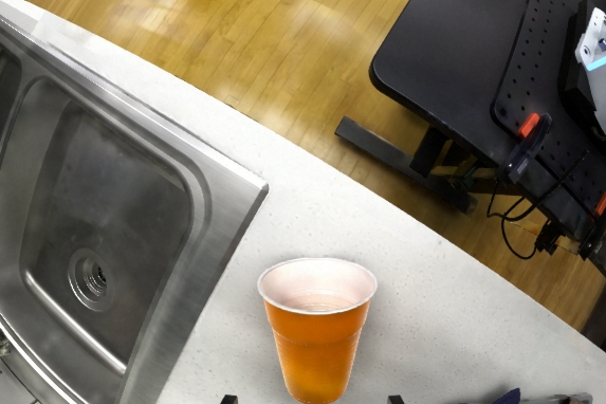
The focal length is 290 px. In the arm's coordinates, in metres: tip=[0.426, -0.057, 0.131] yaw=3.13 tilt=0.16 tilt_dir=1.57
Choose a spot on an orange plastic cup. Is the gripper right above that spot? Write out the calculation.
Orange plastic cup: at (318, 365)
Going straight down, the gripper lands at: (312, 361)
Offset right in the picture ≈ 0.005 m
Offset up in the picture ≈ -0.005 m
Picture right, in the arm's axes = (cos(yaw), sin(yaw)) = (cos(3.13), sin(3.13)) = (-1.000, 0.012)
Picture up, in the arm's axes = (-sin(yaw), cos(yaw)) = (-0.012, -1.000)
Move = offset right * picture right + offset up * picture up = 0.005 * (-1.000, 0.012) + (-0.005) * (-0.012, -1.000) = (-0.005, 0.005) m
Target = tip + move = (0.426, -0.057) + (-0.005, 0.005) = (0.421, -0.052) m
Length of the move = sqrt((-0.005)^2 + 0.005^2) = 0.007 m
Lined up (within 0.02 m)? 0.007 < 0.02, so yes
